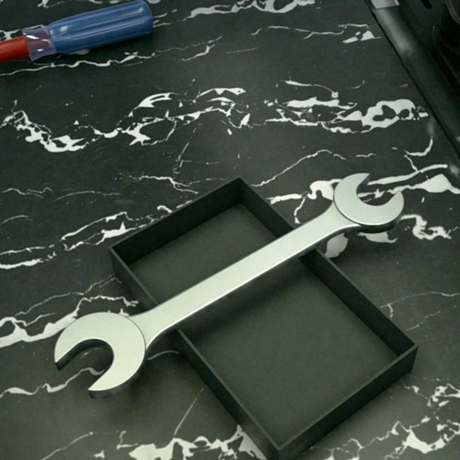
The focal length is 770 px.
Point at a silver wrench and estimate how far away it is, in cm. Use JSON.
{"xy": [74, 338], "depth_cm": 39.7}
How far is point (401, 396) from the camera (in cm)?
41.6
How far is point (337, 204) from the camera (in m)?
0.461
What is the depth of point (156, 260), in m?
0.470
